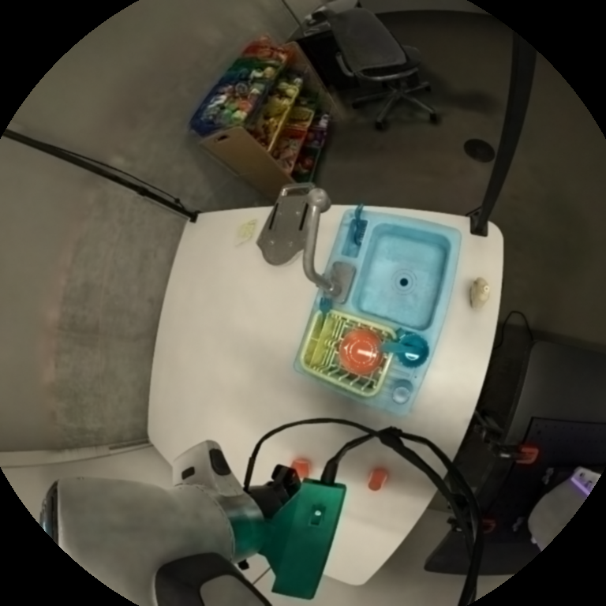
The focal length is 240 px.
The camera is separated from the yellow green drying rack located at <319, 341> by 49 cm.
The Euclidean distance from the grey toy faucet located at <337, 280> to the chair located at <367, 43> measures 149 cm.
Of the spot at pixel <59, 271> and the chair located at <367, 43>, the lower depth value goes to the spot at pixel <59, 271>.
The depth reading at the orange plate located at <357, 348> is 50 cm.
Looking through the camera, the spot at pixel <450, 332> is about 45 cm away.
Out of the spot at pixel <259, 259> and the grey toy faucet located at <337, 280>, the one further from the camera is the spot at pixel <259, 259>.
